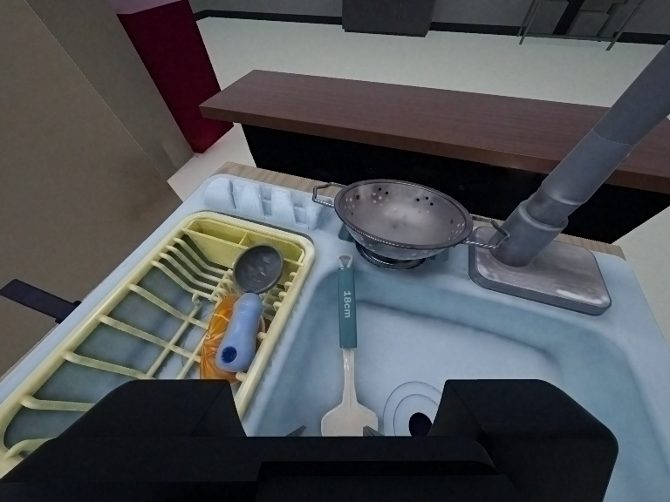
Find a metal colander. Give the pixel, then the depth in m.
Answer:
(405, 228), 0.206 m

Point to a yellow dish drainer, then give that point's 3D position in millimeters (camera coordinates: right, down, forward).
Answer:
[208,227], at (-116, -21, 216)

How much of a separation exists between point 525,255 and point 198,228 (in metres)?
0.27

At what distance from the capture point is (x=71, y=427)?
33 mm

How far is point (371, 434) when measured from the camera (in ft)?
0.35

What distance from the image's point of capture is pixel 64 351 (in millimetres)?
147

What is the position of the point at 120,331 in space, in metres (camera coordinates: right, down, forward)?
(-0.170, 0.064, 0.185)

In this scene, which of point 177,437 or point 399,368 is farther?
point 399,368

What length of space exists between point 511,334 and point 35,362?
345 mm

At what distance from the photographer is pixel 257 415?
0.13 m

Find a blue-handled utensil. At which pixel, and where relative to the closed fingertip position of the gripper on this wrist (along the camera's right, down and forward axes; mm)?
[270,267], offset (-51, -87, 56)

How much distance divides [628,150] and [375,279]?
14.9 cm

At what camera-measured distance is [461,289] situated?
0.17 m

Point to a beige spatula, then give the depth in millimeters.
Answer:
(357,417), 165 millimeters

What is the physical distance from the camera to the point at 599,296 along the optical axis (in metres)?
0.16

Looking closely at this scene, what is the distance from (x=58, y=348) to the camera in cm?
14.8

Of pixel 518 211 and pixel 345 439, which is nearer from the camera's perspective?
pixel 345 439

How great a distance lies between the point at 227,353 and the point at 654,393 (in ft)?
0.81

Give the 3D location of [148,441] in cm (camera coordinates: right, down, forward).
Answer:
(-2.4, 2.4, 3.0)

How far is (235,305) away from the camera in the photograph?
0.15 m
